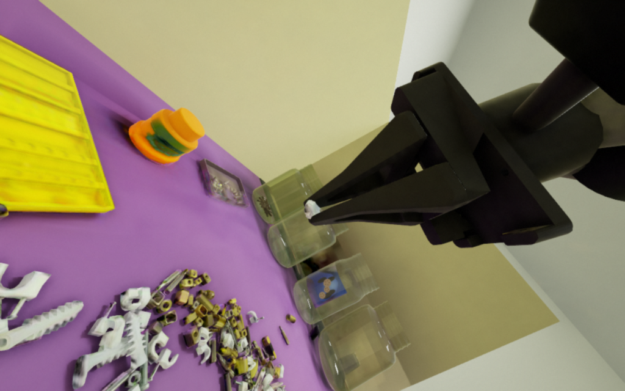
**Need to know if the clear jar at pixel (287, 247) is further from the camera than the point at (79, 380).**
yes

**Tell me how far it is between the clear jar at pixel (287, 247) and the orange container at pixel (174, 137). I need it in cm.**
26.5 cm

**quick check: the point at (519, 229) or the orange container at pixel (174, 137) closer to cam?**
the point at (519, 229)

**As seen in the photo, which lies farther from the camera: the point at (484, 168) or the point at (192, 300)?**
the point at (192, 300)

